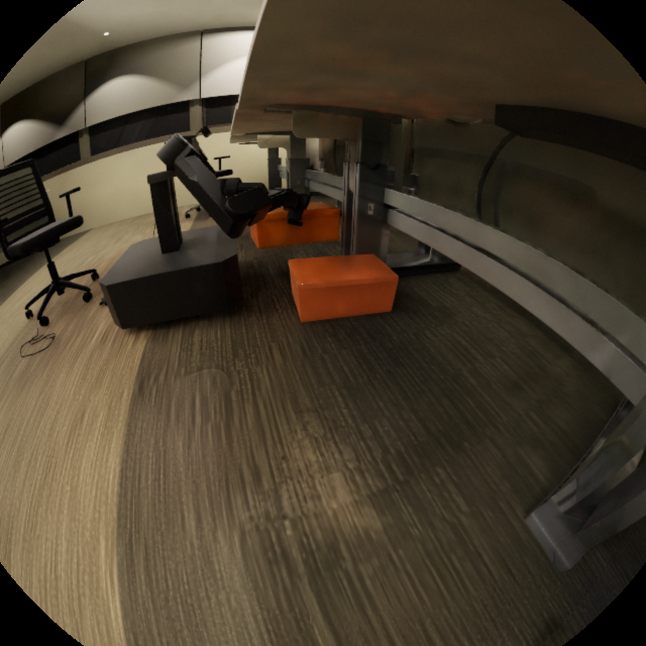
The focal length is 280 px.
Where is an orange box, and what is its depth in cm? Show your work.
Location: (362, 299)
Edge pixels: (292, 295), (392, 305)
Apparent size = √((392 − 292)² + (305 − 295)²) = 100 px
Real size ≈ 41.9 cm
Depth = focal length × real size / apparent size = 280 × 41.9 / 100 = 117.3 cm
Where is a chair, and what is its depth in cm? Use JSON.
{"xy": [28, 218], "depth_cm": 97.1}
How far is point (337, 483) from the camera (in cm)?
56.1
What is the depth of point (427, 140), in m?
1.04
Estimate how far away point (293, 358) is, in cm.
91.6
